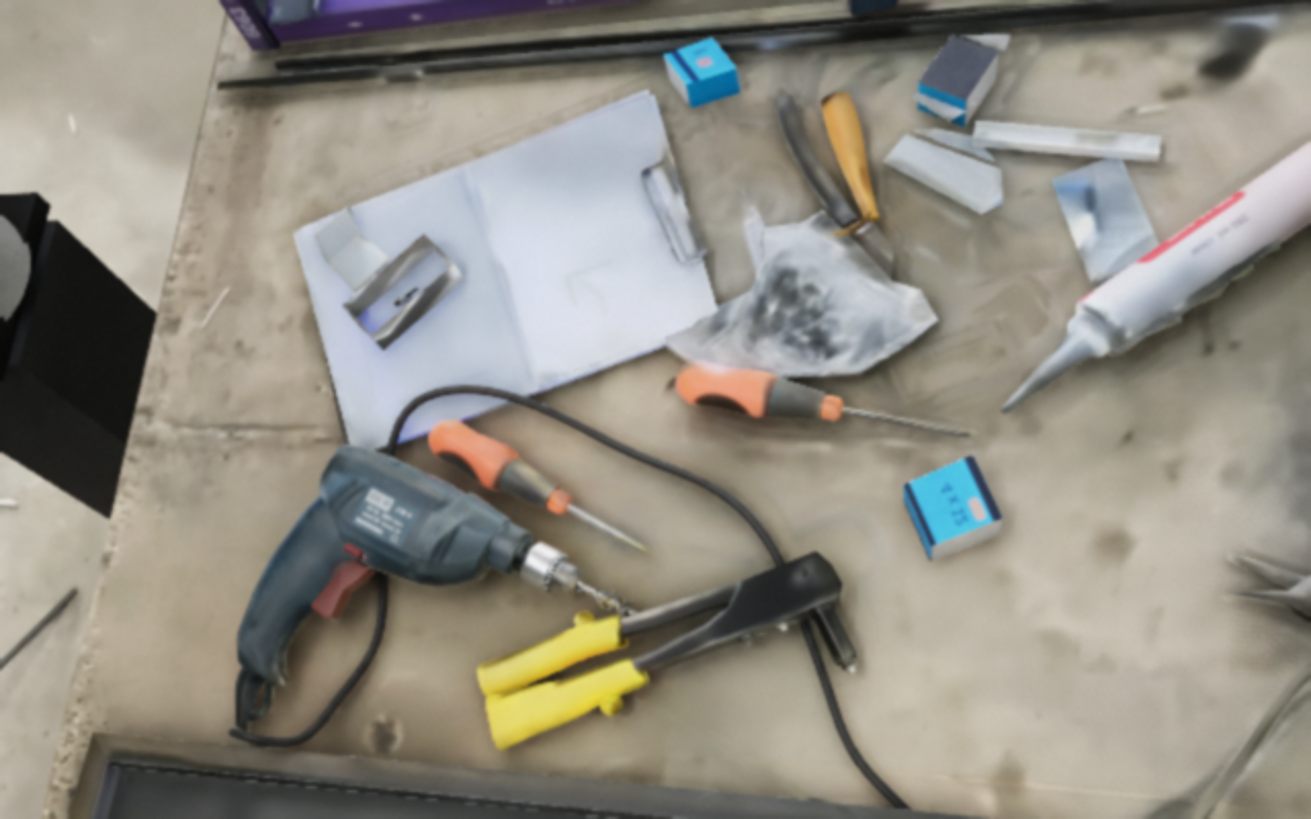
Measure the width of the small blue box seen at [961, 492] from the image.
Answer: The real width of the small blue box seen at [961, 492] is roughly 5.5 centimetres.
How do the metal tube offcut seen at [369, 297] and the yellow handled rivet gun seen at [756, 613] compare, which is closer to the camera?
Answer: From the camera's viewpoint, the closer of the metal tube offcut seen at [369, 297] and the yellow handled rivet gun seen at [756, 613] is the yellow handled rivet gun.
